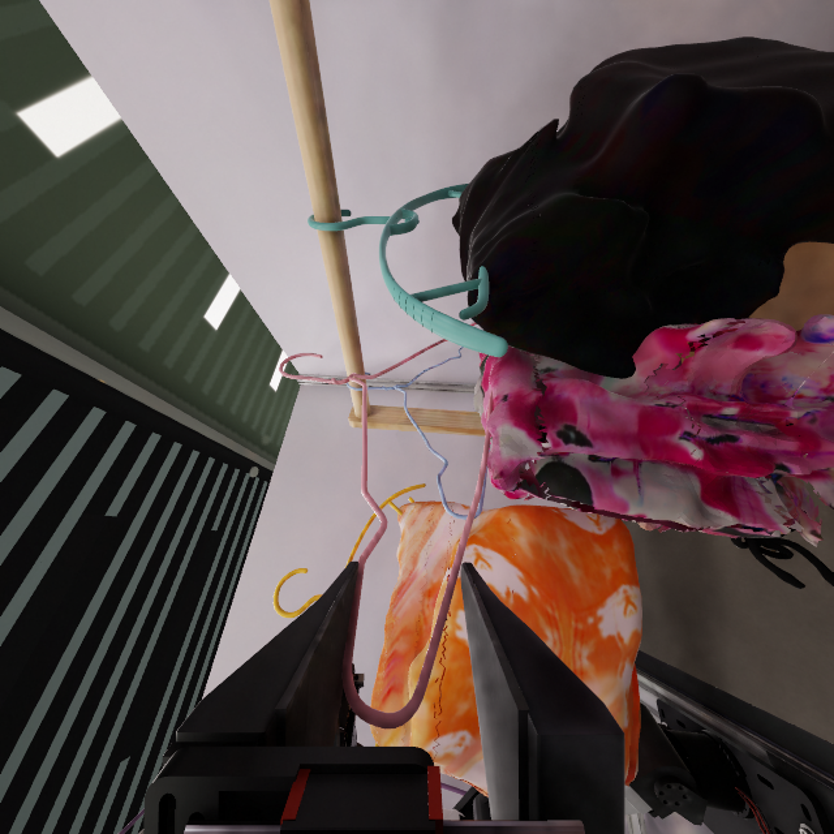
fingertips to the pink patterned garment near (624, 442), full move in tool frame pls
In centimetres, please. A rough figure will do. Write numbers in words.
Right: fourteen centimetres, up: eight centimetres, forward: three centimetres

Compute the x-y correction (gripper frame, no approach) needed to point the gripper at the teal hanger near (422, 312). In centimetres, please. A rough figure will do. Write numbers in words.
Right: one centimetre, up: fifteen centimetres

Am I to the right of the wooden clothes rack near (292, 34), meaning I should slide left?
Yep

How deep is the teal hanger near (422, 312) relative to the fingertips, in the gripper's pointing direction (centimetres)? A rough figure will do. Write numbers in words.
One centimetre

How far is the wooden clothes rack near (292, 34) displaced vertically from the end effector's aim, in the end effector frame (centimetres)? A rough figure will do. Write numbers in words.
Up: thirty-seven centimetres

